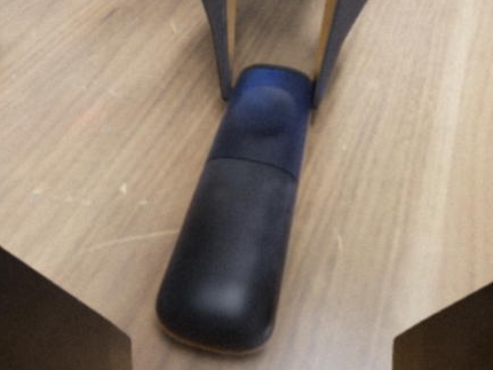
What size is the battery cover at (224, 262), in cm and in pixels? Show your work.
True span ≈ 6.8 cm
Endpoints: (207, 348), (245, 160)
Span in pixels = √((245 − 207)² + (348 − 160)²) = 192 px
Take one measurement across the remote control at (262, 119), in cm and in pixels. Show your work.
True span ≈ 4.0 cm
Endpoints: (224, 109), (308, 131)
Span in pixels = √((308 − 224)² + (131 − 109)²) = 87 px
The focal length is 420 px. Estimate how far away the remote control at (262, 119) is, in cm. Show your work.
Distance from the camera = focal length × true span ÷ span in pixels = 420 × 4.0 ÷ 87 = 19.3 cm
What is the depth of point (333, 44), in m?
0.175
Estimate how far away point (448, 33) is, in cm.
27.0
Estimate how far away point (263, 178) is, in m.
0.163
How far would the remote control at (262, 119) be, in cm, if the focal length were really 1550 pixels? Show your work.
Distance from the camera = focal length × true span ÷ span in pixels = 1550 × 4.0 ÷ 87 = 71.3 cm
